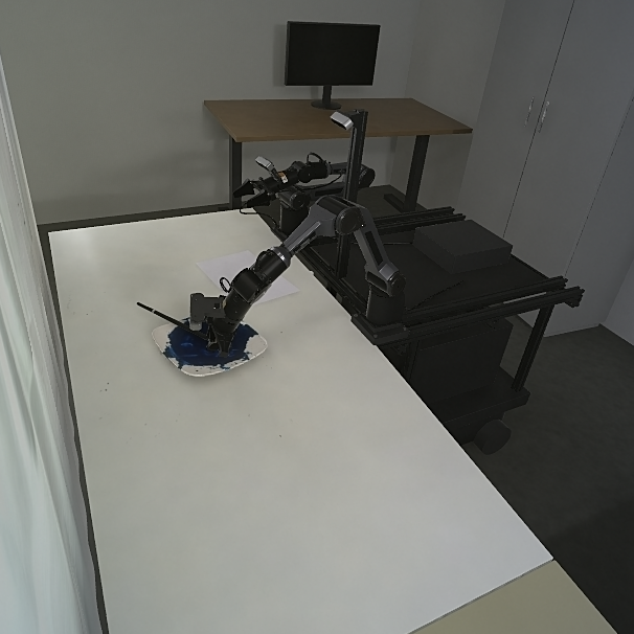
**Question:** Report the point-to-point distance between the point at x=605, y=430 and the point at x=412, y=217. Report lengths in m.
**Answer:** about 1.23 metres

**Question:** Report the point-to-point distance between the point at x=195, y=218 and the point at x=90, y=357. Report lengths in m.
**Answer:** about 0.84 metres

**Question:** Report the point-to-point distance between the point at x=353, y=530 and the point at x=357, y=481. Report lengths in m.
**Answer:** about 0.11 metres

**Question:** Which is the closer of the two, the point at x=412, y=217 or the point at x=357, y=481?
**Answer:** the point at x=357, y=481

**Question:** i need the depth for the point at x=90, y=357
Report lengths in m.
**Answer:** about 1.37 metres

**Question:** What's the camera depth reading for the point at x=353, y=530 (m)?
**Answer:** about 1.03 metres

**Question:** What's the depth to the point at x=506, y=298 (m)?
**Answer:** about 1.81 metres

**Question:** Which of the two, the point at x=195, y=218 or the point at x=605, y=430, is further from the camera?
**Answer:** the point at x=605, y=430

